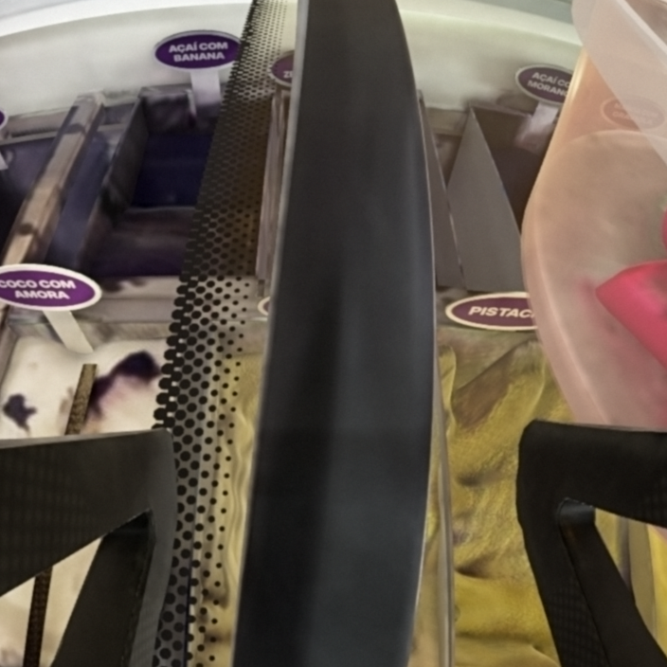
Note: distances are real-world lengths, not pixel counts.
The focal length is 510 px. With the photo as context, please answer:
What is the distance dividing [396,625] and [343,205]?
0.231 feet

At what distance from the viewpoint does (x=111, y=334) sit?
10.88 inches

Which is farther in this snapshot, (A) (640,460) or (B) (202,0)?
(B) (202,0)

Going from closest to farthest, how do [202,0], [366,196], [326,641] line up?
[326,641], [366,196], [202,0]

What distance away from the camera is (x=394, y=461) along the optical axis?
7.5 cm

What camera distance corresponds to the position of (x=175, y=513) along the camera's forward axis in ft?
0.226

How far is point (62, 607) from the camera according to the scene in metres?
0.213

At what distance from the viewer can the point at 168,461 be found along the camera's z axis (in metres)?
0.066

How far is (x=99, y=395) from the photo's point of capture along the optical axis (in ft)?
0.857

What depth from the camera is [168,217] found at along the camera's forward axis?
1.194 feet

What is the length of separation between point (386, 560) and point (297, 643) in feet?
0.062

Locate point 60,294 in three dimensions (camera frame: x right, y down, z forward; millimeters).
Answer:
(-141, -23, 237)

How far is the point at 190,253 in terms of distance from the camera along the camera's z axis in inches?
4.90

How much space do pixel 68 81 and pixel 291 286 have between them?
1.408 feet

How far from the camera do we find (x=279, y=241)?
0.087 metres

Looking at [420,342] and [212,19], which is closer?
[420,342]

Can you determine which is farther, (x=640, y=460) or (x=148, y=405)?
(x=148, y=405)

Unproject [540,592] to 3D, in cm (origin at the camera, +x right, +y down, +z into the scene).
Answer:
(3.1, 3.6, 6.2)

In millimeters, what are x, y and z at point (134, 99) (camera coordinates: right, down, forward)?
(-171, -212, 396)

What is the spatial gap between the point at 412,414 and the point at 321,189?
1.67 inches

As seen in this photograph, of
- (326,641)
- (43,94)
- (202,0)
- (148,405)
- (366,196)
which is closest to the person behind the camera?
(326,641)

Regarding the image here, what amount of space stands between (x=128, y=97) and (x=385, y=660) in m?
0.462

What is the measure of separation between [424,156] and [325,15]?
5.6 cm
